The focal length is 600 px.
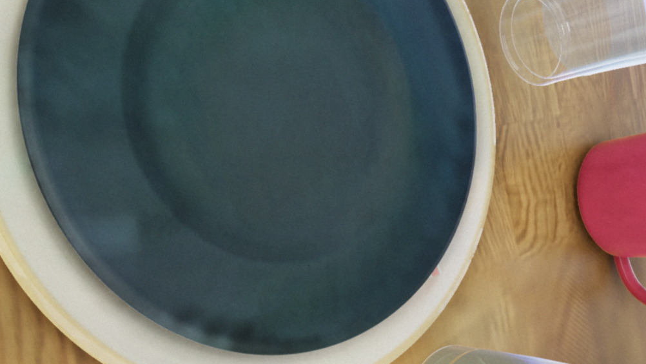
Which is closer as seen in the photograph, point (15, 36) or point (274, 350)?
point (15, 36)

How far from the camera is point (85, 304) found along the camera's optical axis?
21.7 cm

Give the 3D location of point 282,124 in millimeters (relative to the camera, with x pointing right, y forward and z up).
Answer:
(-19, 279, 27)

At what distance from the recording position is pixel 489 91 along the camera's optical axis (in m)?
0.332

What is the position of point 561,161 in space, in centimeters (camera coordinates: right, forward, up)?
(15.6, 39.9, 1.3)

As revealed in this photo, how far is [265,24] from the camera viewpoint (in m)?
0.278

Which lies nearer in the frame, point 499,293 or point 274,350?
point 274,350

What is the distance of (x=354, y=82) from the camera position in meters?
0.302

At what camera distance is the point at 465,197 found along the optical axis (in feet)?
1.019

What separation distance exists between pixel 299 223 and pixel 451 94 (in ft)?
0.353

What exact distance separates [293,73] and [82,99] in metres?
0.101

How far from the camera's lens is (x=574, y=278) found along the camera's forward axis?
39.7cm

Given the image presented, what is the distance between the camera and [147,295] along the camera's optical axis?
223 mm

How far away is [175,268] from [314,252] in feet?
0.222

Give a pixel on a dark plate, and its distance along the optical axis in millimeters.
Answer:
(335, 182), 291 millimeters

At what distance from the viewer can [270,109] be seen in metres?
0.277

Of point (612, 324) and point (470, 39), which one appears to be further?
point (612, 324)

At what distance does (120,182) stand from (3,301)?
6.3 cm
